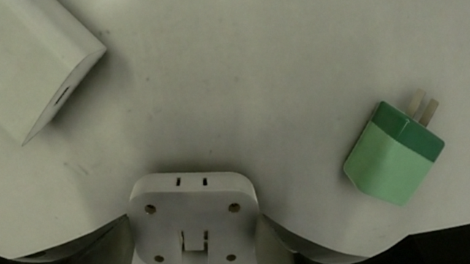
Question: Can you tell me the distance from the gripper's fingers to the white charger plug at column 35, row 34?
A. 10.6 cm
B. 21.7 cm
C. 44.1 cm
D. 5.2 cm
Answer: A

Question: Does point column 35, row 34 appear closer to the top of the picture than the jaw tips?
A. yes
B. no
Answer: A

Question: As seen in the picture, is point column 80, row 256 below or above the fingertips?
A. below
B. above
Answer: A

